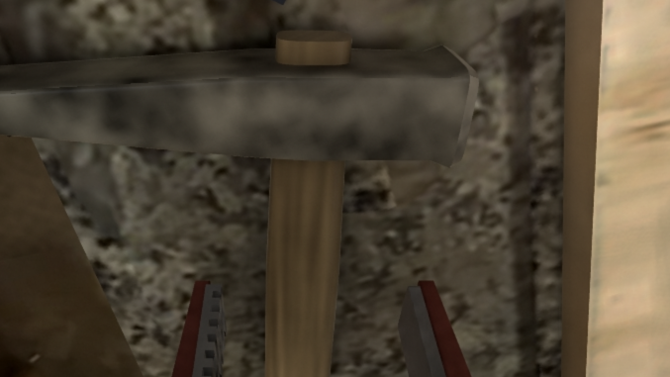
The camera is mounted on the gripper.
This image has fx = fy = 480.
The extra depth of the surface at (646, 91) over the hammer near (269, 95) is 2.2 cm.
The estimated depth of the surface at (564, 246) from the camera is 19.0 cm.
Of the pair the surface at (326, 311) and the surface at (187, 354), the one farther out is the surface at (326, 311).
